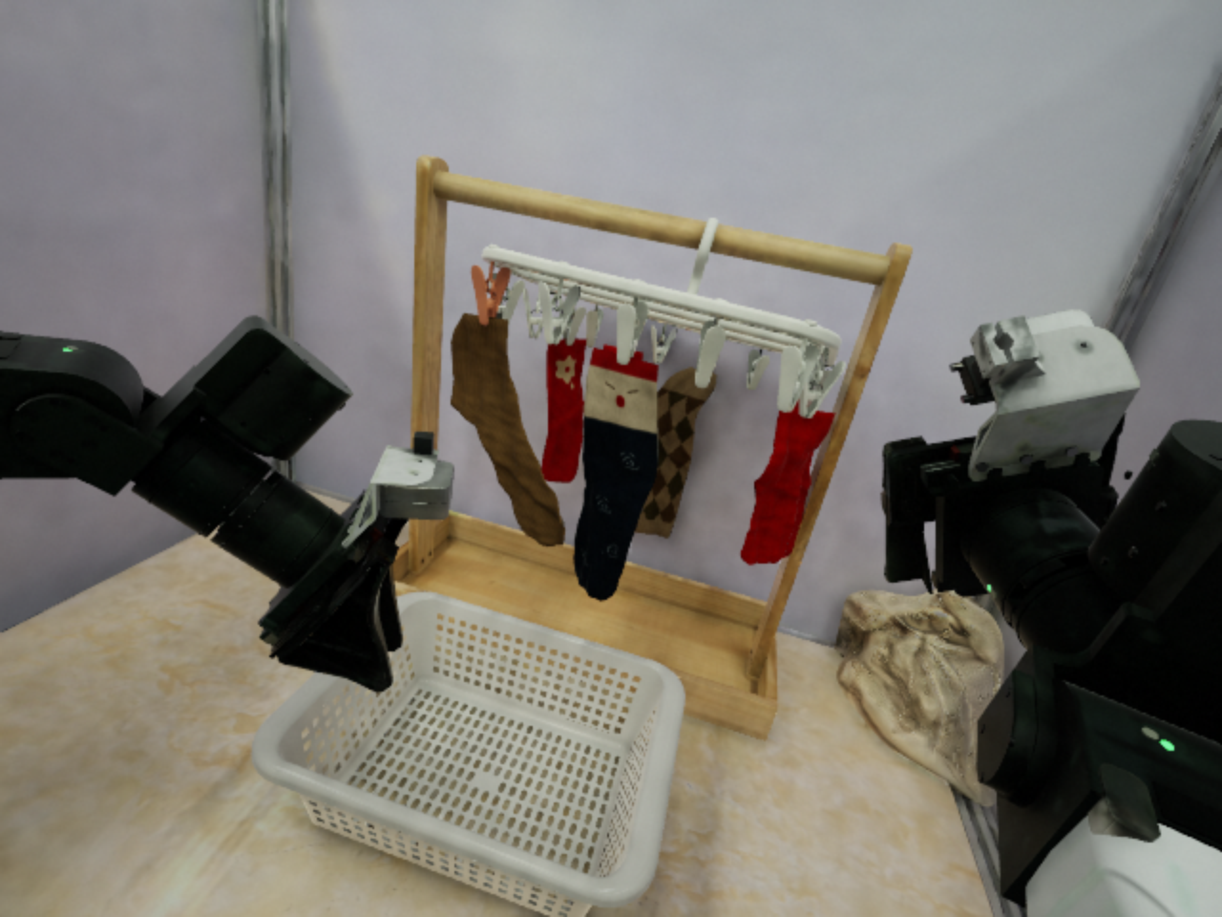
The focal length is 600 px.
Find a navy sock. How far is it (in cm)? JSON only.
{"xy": [621, 444], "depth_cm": 52.7}
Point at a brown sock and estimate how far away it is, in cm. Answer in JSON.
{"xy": [506, 436], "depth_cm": 58.5}
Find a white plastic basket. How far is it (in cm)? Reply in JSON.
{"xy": [359, 805], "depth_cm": 46.6}
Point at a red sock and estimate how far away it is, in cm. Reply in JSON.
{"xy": [789, 434], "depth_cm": 59.8}
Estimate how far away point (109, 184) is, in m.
0.731
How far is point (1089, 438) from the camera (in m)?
0.285
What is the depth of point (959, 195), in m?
0.749
